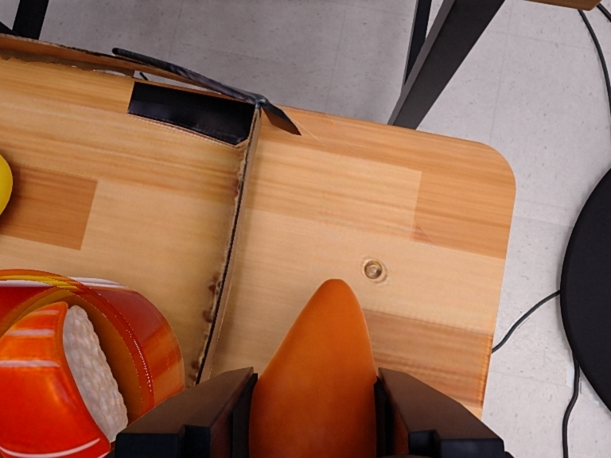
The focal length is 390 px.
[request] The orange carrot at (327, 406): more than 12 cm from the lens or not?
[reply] no
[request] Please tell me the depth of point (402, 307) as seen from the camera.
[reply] roughly 15.5 cm
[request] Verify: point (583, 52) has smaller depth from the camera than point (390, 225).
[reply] no
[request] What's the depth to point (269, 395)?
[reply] roughly 8.6 cm
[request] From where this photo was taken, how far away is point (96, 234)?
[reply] roughly 16.2 cm
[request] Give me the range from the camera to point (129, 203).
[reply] roughly 16.3 cm
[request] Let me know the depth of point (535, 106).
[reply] roughly 69.7 cm
